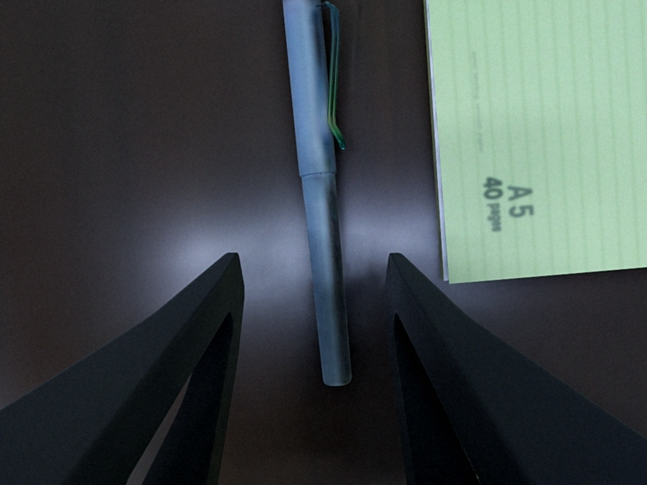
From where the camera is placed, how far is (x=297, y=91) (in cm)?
13.7

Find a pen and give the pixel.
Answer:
(322, 268)

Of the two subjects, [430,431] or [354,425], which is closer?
[430,431]

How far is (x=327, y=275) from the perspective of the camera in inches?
5.51

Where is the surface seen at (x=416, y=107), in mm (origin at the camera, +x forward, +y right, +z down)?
(148, 34, -50)

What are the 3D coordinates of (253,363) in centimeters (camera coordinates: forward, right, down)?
(15.6, -2.7, 4.8)

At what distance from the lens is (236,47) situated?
0.499 ft

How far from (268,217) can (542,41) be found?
0.115 m

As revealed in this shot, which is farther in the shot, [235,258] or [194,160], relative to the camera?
[194,160]

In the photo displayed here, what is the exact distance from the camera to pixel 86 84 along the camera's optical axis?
0.157 meters

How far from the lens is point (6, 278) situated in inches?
6.39

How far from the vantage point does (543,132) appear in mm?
138

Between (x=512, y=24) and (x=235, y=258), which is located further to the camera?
(x=512, y=24)

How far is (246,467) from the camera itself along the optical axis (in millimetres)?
158

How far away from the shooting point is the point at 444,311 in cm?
6.8

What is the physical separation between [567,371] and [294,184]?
123 mm

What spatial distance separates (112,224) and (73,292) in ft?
0.106

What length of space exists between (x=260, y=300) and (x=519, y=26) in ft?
0.446
